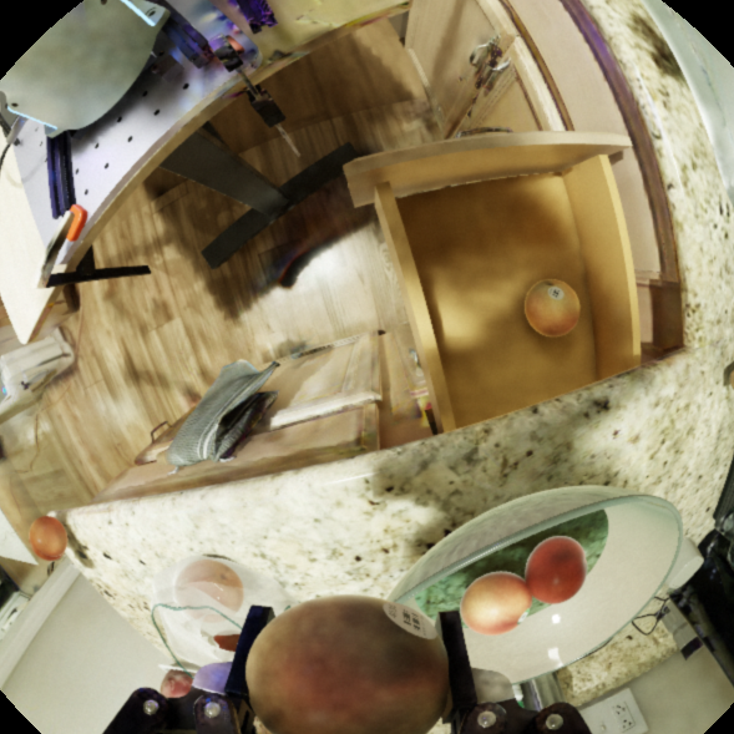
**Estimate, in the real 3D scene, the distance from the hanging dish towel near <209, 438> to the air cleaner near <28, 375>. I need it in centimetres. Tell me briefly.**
Just about 150 cm.

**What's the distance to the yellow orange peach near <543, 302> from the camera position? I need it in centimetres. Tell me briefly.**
Approximately 32 cm.

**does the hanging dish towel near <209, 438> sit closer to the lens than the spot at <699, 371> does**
no

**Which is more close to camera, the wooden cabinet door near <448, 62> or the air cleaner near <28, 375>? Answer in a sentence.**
The wooden cabinet door is nearer the lens.

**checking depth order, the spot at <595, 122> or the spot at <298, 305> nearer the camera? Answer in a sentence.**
The spot at <595, 122> is in front.

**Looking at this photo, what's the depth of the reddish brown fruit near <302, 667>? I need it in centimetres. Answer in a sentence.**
The camera is 6 cm from the reddish brown fruit near <302, 667>.

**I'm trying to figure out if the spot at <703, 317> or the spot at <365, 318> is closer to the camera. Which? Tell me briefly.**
The spot at <703, 317>, it seems.

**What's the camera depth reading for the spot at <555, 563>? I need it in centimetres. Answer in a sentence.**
It's 21 cm away.

